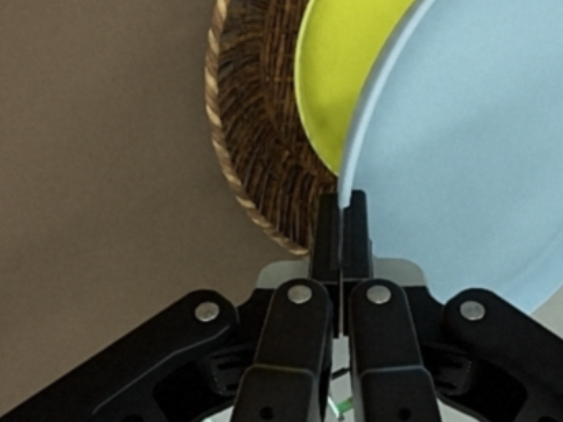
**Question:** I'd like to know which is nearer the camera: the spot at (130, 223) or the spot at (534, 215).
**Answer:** The spot at (534, 215).

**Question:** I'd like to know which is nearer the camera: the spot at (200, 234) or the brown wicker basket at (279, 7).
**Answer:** The brown wicker basket at (279, 7).

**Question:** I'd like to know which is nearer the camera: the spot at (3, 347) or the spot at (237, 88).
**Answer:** The spot at (237, 88).

